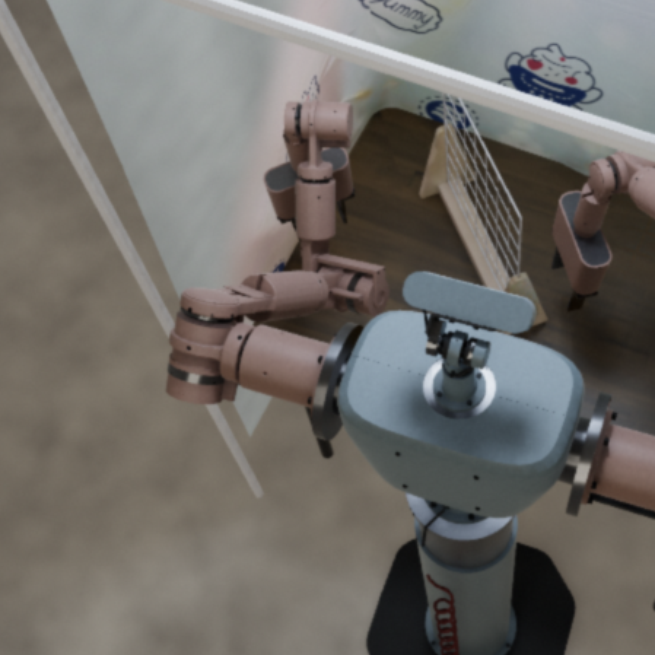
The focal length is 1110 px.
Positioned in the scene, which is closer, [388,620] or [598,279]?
[598,279]

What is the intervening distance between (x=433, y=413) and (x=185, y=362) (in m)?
0.38

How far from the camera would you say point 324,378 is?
57.67 inches

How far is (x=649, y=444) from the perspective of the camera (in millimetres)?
1401

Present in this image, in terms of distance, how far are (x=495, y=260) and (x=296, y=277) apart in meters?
0.59

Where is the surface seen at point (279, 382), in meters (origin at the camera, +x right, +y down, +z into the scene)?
(-0.066, 0.076, 1.525)

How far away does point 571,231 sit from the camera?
1837mm

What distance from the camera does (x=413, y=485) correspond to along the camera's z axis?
1521mm

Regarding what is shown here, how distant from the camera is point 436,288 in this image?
1.30 metres

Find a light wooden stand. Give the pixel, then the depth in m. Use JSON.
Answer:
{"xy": [435, 171], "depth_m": 2.230}

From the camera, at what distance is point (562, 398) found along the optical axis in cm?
138.2

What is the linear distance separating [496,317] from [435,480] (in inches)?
11.39

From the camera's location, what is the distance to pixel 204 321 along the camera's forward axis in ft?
5.11

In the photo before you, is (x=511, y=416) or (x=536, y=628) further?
(x=536, y=628)

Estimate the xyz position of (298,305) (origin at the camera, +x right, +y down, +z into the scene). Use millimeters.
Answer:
(-45, -33, 1708)

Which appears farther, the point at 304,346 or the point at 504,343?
the point at 304,346

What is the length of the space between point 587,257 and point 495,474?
576 millimetres

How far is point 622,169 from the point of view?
5.536ft
